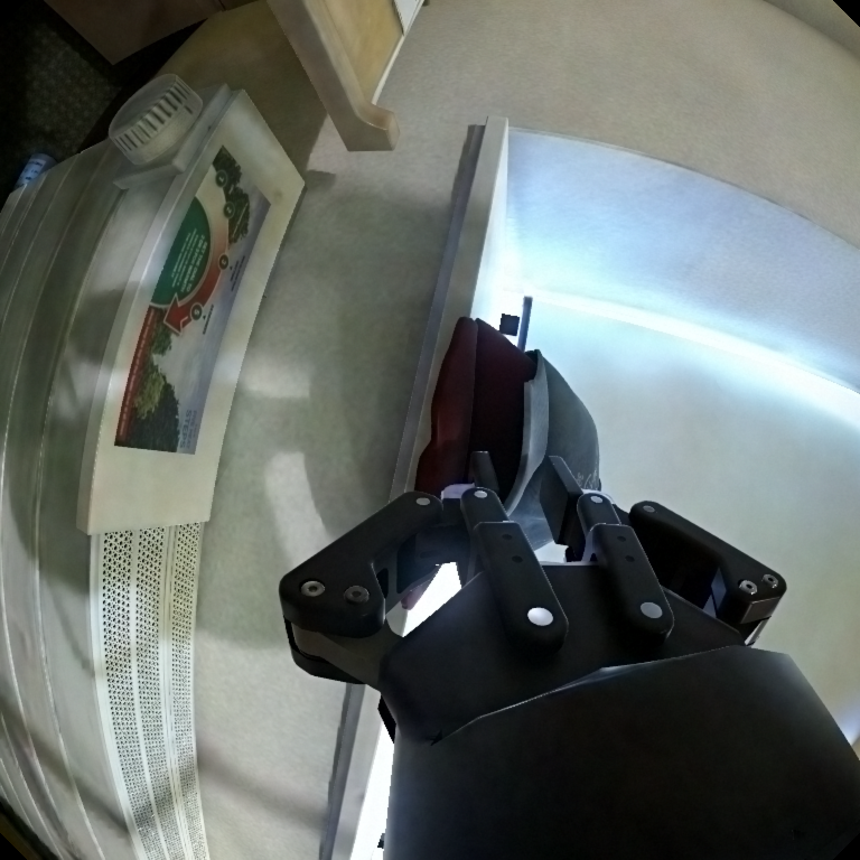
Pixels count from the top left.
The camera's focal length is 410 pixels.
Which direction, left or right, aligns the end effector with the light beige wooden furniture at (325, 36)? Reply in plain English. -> Hmm, left.
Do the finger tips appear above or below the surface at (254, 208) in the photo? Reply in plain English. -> In the photo, the finger tips are below the surface at (254, 208).
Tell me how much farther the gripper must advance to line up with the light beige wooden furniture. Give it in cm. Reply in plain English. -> The light beige wooden furniture is 2.9 cm ahead.
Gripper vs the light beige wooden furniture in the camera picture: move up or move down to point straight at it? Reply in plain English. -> Direction: up.
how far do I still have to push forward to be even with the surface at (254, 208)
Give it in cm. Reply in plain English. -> Approx. 13.3 cm.
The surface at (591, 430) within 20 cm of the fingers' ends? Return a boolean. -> True
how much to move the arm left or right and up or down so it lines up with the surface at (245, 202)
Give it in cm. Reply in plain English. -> It needs 17.5 cm left and 15.1 cm up.
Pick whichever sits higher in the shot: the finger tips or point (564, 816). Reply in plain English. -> In the shot, the finger tips appear higher than point (564, 816).
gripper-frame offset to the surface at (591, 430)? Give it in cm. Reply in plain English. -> Shift 7.0 cm right, 1.2 cm down and 9.4 cm forward.
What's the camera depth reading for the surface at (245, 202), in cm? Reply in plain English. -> Depth: 24.3 cm.
